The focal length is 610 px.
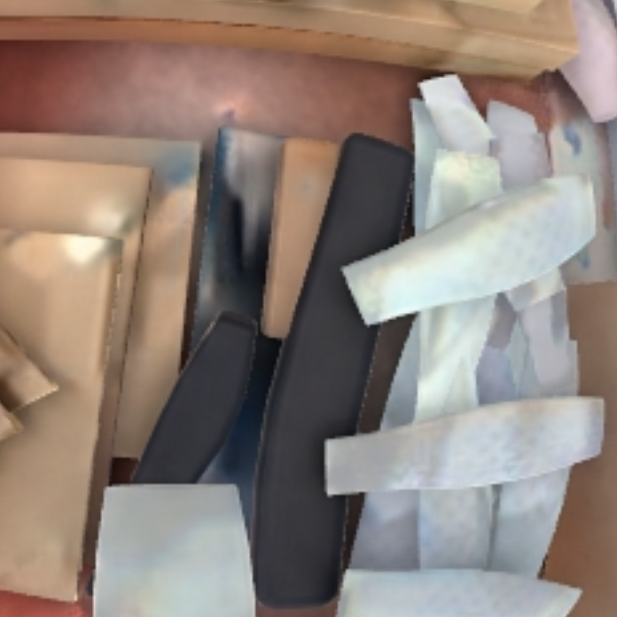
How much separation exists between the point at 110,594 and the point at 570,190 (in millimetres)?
157

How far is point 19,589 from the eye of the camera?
0.527ft

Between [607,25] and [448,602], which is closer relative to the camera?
[448,602]

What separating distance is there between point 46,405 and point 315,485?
80 mm

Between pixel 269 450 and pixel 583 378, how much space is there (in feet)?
0.373

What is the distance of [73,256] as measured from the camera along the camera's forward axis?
16.5cm

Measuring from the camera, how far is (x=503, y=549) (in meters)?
0.175

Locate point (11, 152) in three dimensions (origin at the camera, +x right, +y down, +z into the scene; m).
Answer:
(-0.091, -0.048, 0.168)

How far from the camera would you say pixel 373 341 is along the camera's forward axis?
0.171 meters

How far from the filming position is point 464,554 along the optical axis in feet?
0.562

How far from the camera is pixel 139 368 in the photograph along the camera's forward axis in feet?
0.578

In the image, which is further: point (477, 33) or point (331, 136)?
point (331, 136)

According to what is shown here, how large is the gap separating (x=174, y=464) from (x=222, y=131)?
3.94 inches

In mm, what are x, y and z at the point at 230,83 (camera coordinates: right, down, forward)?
(-24, -74, 190)

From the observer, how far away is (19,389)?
158mm

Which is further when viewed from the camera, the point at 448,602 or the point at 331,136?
the point at 331,136

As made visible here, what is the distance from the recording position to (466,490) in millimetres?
171
